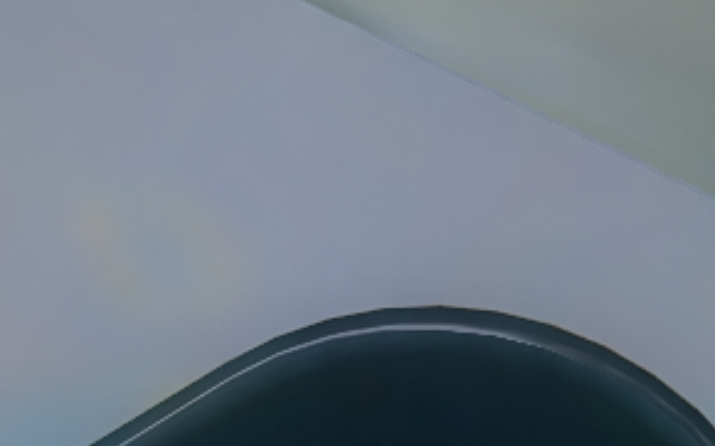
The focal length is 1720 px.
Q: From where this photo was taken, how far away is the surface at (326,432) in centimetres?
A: about 25.0 centimeters
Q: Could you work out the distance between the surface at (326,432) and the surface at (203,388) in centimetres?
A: about 2.5 centimeters
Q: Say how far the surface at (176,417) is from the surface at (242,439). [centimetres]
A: about 1.5 centimeters
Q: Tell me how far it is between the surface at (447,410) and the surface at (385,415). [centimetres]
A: about 0.9 centimeters
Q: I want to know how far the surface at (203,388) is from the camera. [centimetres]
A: about 23.3 centimeters
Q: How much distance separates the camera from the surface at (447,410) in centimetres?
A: about 24.8 centimeters
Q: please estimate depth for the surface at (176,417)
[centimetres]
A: about 23.1 centimeters
